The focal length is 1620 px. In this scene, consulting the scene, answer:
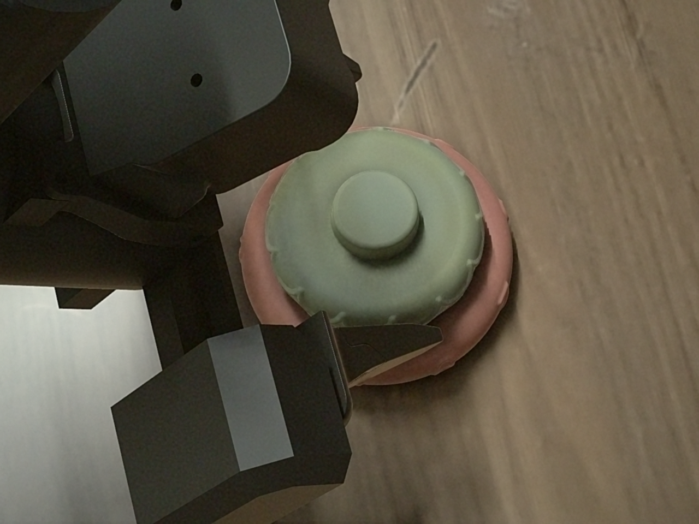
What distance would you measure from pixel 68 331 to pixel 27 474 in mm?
47

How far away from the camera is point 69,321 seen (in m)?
0.515

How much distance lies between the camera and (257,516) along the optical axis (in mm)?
394

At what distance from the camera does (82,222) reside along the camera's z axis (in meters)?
0.382

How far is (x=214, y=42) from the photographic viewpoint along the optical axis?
35.9 centimetres

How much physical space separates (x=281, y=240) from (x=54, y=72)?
12.5cm

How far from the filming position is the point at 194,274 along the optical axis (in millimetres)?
414

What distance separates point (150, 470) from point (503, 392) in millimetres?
145

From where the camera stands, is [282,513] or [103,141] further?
[282,513]

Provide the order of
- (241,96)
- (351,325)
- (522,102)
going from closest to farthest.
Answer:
(241,96)
(351,325)
(522,102)

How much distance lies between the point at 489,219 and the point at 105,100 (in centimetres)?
17.1

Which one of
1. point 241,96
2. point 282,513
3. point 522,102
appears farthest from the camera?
point 522,102

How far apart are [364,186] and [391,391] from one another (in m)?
0.068

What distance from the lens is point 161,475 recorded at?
0.395 metres

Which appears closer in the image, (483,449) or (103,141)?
(103,141)

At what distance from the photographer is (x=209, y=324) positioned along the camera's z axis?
1.327 ft

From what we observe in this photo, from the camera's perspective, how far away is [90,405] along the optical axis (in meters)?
0.505

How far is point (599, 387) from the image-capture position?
507 millimetres

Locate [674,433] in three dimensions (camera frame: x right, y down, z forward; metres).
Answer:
(0.101, 0.053, 0.502)

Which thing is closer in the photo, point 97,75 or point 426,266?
point 97,75

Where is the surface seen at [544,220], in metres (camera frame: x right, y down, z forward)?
(0.064, -0.013, 0.527)

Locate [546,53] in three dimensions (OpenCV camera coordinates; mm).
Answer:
(67, -71, 549)

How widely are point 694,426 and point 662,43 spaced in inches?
5.28
